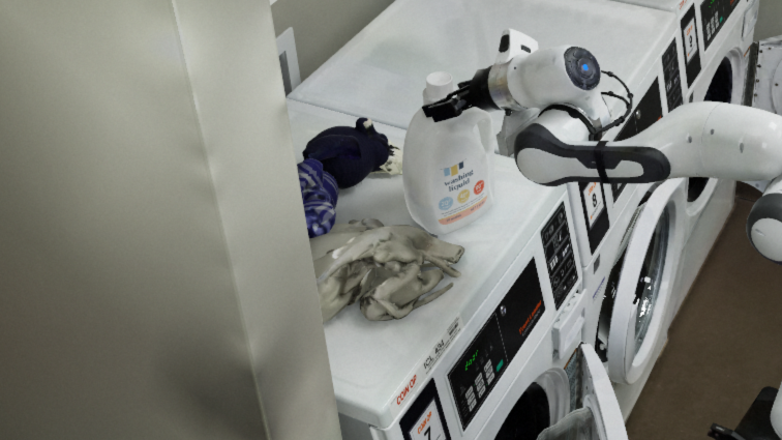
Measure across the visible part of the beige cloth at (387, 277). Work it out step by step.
Actual span ≈ 15.5 cm
Endpoints: (386, 226), (389, 319)
Apparent span = √((389 − 386)² + (319 − 226)²) = 93 px
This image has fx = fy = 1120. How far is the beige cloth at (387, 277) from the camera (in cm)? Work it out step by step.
Distance = focal length × actual span ÷ apparent span = 1120 × 15.5 ÷ 93 = 186.7 cm
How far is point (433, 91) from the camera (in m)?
1.908
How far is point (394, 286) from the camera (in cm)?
185.1
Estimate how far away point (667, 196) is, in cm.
267.1
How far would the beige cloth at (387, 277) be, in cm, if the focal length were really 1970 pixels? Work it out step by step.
Distance = focal length × actual span ÷ apparent span = 1970 × 15.5 ÷ 93 = 328.3 cm
